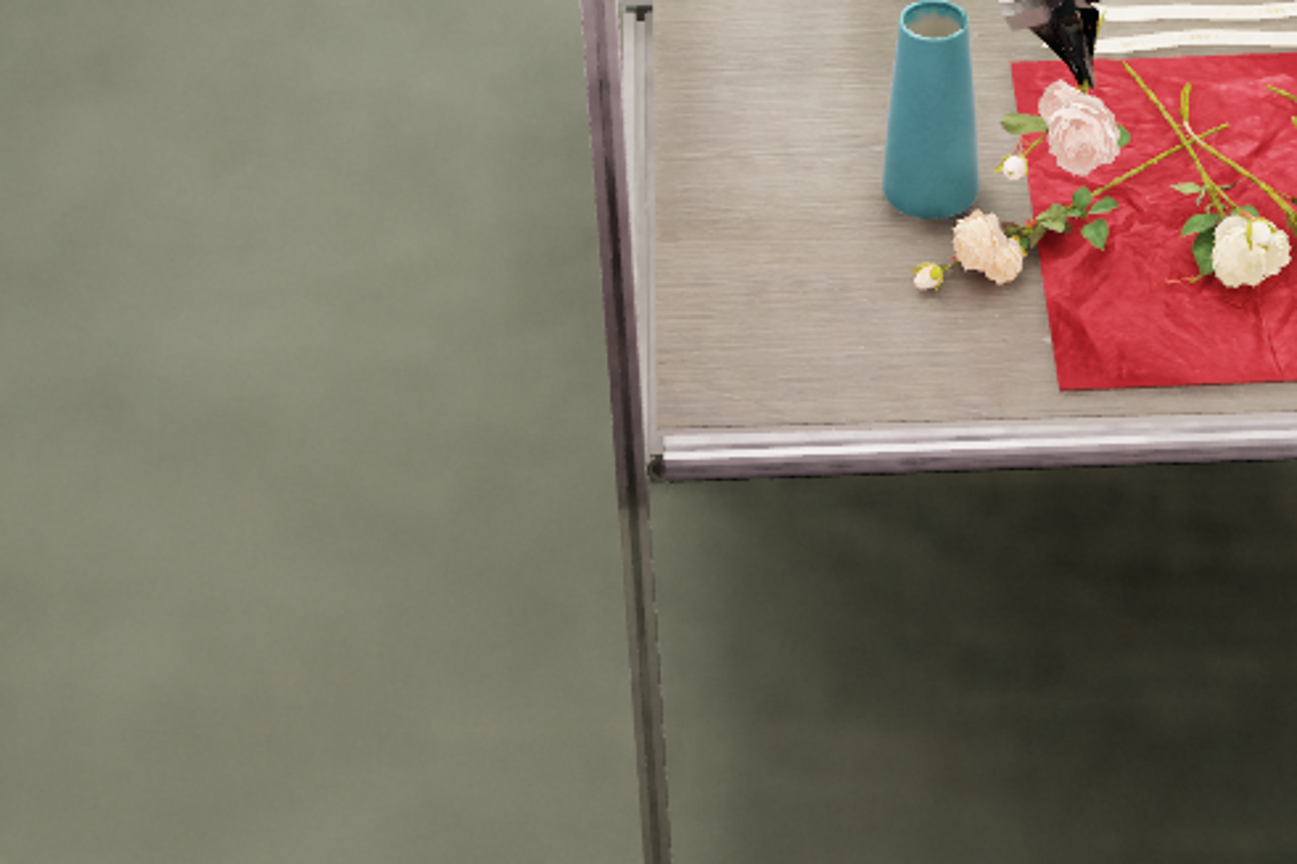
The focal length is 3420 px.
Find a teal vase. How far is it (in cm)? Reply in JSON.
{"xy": [939, 85], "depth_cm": 343.0}
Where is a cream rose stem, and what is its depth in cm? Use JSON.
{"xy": [1266, 247], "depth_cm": 337.4}
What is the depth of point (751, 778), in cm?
398.2
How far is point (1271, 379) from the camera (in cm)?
335.5
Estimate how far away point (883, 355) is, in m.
3.39
